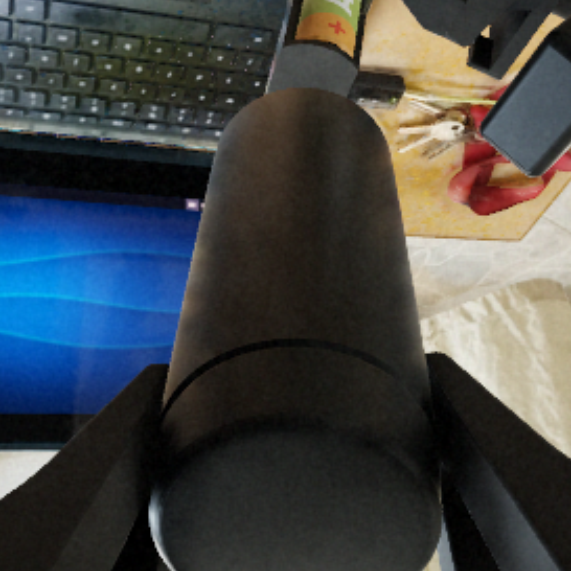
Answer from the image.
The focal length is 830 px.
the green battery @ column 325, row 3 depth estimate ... 19.2 cm
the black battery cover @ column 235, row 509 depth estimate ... 9.1 cm
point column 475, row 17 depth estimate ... 28.2 cm
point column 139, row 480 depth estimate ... 9.4 cm
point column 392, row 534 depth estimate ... 9.2 cm
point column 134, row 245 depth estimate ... 56.2 cm
